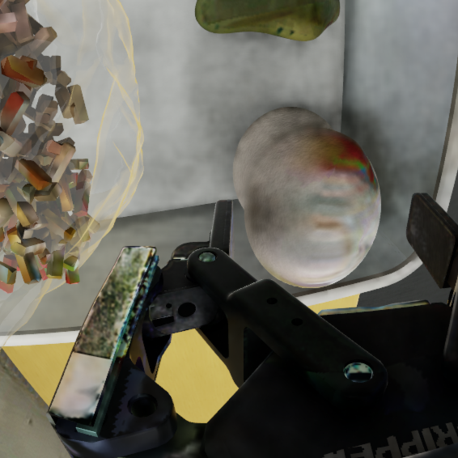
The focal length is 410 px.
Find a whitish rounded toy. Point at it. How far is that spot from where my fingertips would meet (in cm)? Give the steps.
Where the fingertips would meet: pixel (320, 208), depth ~ 16.7 cm
Whitish rounded toy: pixel (293, 217), depth ~ 15.5 cm
Ahead = object depth - fingertip depth = 15.5 - 16.7 = -1.2 cm
Right of the fingertips ~ -1.3 cm
Down from the fingertips ~ 0.2 cm
Straight-line distance = sqrt(ahead**2 + right**2 + down**2) = sqrt((-1.2)**2 + (-1.3)**2 + 0.2**2) = 1.8 cm
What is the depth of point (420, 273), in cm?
167.9
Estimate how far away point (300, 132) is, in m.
0.170
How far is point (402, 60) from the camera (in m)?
0.175
